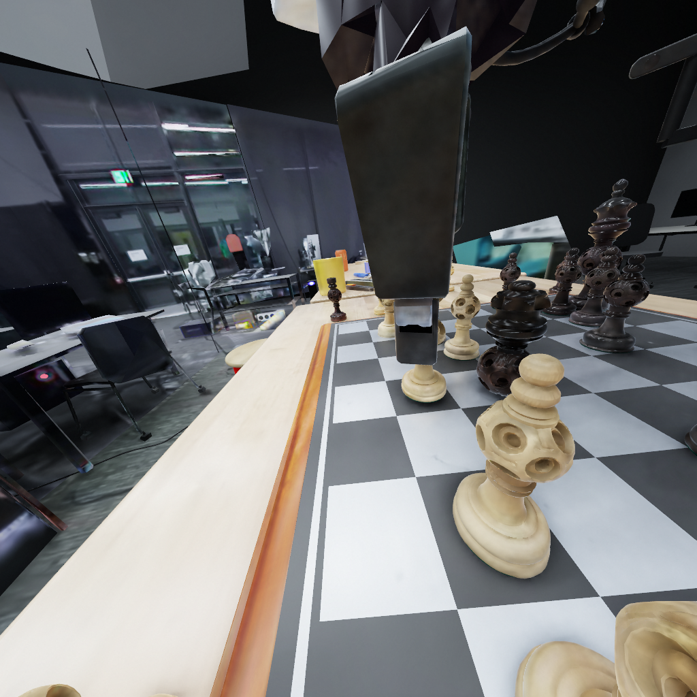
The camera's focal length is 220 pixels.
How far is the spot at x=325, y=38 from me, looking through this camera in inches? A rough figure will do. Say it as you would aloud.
three inches
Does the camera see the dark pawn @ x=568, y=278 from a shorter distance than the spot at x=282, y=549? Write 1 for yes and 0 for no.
0
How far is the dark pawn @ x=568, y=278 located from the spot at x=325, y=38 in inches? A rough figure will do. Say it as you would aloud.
eleven inches
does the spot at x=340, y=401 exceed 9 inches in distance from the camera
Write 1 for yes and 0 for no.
0
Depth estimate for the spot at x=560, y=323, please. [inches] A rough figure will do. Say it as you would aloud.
nine inches
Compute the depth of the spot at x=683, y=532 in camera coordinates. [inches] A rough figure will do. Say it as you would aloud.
three inches
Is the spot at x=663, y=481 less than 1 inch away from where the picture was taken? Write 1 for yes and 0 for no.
0
